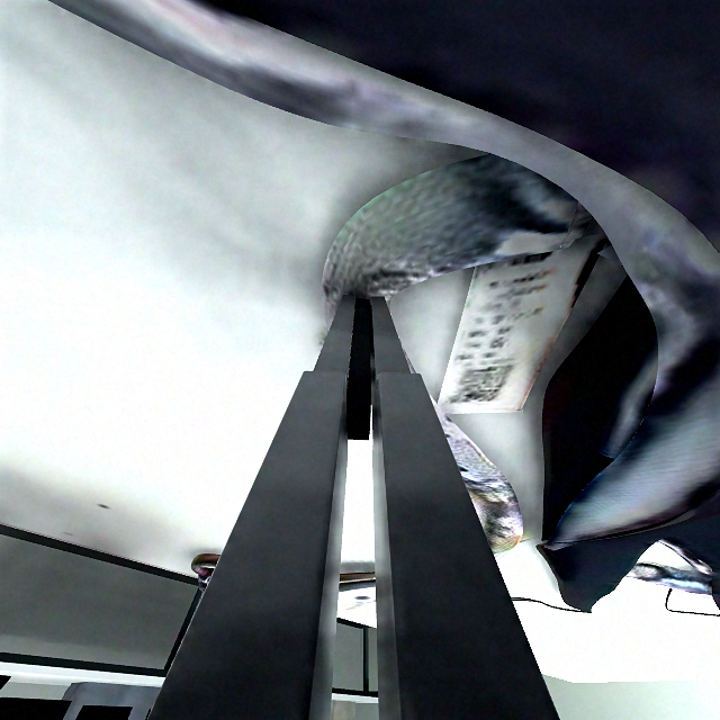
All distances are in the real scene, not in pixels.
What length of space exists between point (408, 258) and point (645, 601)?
1.562 feet

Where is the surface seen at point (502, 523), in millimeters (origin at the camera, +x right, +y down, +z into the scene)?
(92, 106, 158)

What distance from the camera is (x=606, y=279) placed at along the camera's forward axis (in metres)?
0.078

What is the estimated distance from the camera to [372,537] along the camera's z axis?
194 mm

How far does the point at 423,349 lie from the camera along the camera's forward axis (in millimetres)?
94

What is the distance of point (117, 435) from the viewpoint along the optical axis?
0.423 ft

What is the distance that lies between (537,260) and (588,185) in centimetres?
4.6

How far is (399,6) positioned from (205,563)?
0.312 m

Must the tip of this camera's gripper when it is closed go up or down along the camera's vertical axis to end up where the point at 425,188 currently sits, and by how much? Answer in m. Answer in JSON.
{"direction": "up", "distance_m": 0.027}

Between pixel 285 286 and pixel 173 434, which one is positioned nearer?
pixel 285 286

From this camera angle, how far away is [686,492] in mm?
80

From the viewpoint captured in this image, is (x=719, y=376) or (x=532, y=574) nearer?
(x=719, y=376)

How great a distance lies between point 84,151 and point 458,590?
11.5 centimetres

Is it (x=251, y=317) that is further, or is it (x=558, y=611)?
(x=558, y=611)

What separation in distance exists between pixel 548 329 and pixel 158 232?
0.131m

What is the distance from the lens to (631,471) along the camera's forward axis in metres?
0.086

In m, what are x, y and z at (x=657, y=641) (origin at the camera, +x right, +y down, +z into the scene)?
(0.487, 0.462, 0.399)

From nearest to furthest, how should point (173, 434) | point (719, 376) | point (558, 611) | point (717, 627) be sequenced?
point (719, 376), point (173, 434), point (558, 611), point (717, 627)

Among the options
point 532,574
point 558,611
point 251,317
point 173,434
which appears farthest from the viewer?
point 558,611

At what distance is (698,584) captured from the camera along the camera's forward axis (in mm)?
219

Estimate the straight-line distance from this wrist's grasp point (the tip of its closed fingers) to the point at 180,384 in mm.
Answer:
88

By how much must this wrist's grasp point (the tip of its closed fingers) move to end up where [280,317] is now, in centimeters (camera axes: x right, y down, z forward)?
(-3.0, -0.1, 0.8)

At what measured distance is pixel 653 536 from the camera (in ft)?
0.438

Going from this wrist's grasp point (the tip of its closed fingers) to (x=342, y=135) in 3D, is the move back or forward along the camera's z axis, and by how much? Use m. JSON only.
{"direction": "back", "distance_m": 0.020}

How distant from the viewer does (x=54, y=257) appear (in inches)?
3.08

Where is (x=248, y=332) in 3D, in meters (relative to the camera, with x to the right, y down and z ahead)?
(-0.042, -0.010, 0.092)
